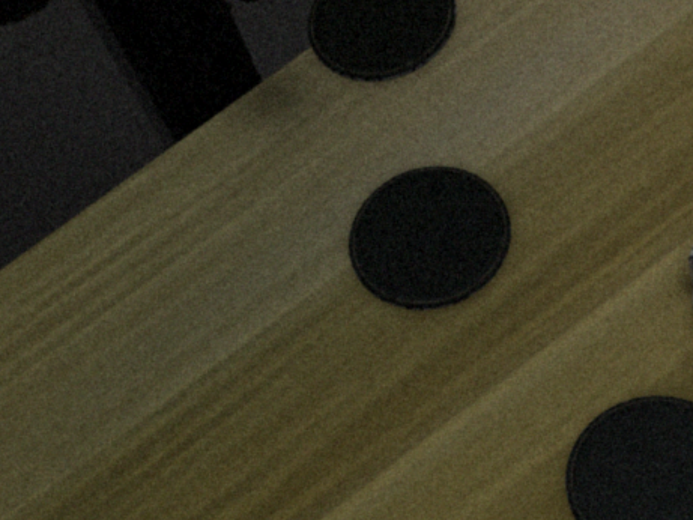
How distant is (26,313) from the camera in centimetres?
101.8

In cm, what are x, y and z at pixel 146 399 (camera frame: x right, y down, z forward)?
(-12.8, 8.9, 96.4)

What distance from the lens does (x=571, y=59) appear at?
102.2 cm

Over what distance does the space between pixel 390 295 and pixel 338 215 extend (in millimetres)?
75

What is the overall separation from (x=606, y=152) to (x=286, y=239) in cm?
21.8

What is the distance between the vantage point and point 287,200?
1.016 meters

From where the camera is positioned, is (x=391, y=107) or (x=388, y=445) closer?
(x=388, y=445)

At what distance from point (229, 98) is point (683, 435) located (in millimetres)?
697

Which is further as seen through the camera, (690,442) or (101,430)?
(101,430)

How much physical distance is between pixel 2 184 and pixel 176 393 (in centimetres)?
115.1

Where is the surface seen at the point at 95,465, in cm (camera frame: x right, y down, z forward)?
(-15.9, 13.0, 94.8)

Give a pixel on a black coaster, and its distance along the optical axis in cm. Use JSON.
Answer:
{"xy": [388, 42], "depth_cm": 105.8}

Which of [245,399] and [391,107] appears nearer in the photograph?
[245,399]

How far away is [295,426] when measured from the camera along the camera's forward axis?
3.053 feet

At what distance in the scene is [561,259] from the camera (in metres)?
0.947

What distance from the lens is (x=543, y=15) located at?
104.5 centimetres

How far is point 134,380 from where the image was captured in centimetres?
97.3

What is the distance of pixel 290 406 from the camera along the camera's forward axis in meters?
0.938
